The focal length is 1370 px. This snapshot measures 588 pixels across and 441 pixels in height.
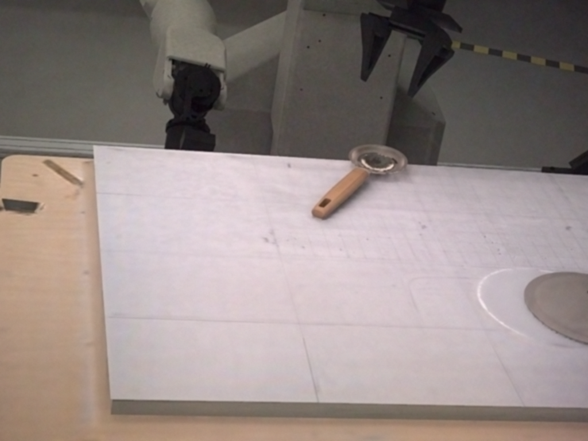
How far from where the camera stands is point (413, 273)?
1500mm

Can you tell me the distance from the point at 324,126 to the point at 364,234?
780 mm

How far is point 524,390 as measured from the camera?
1.334m

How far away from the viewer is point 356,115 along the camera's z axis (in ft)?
7.593

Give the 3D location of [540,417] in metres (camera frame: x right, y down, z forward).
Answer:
(0.237, 0.190, 1.324)

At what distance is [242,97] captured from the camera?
2.471 meters

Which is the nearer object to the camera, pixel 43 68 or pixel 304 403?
pixel 304 403

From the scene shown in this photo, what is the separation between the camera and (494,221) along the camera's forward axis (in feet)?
5.371

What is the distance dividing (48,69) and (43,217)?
191.7 centimetres

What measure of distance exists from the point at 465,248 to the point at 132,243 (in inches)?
15.02

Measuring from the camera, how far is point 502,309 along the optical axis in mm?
1461

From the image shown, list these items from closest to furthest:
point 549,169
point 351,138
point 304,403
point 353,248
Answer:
point 304,403, point 353,248, point 351,138, point 549,169

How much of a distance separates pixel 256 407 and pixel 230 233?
0.303m

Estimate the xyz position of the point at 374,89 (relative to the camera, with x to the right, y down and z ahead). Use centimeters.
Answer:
(13.4, -21.9, 229.4)

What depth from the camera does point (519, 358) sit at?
1383mm

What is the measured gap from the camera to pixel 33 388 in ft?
4.115

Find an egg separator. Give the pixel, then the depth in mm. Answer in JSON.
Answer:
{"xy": [385, 160], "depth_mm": 1721}

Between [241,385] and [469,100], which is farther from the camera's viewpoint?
[469,100]
